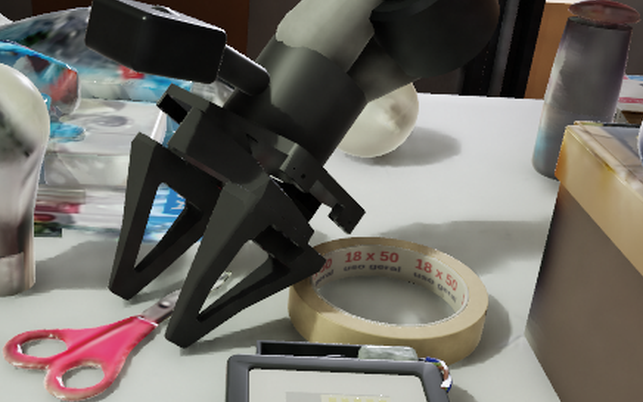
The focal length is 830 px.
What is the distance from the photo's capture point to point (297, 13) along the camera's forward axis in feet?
1.262

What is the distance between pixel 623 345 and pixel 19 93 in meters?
0.272

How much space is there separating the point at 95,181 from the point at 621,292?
1.055ft

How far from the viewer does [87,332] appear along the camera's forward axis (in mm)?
375

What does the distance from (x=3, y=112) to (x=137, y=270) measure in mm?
102

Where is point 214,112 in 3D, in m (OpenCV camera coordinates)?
(-0.050, -0.041, 0.382)

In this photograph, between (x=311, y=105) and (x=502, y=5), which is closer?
(x=311, y=105)

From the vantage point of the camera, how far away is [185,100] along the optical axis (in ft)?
1.298

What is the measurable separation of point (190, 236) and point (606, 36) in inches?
12.46

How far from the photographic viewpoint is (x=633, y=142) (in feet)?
1.166

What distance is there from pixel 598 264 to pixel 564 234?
36mm

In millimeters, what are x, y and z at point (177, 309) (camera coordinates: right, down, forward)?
(-65, 49, 364)

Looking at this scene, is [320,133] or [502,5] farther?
[502,5]

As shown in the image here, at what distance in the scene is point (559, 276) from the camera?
0.380m

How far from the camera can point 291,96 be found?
377 millimetres

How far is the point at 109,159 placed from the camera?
506mm

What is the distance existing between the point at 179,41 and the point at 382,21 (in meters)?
0.099

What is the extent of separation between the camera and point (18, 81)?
365 millimetres

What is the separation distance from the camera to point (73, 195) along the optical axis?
506mm

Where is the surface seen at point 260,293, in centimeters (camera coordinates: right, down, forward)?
(-2.9, 4.4, 38.3)
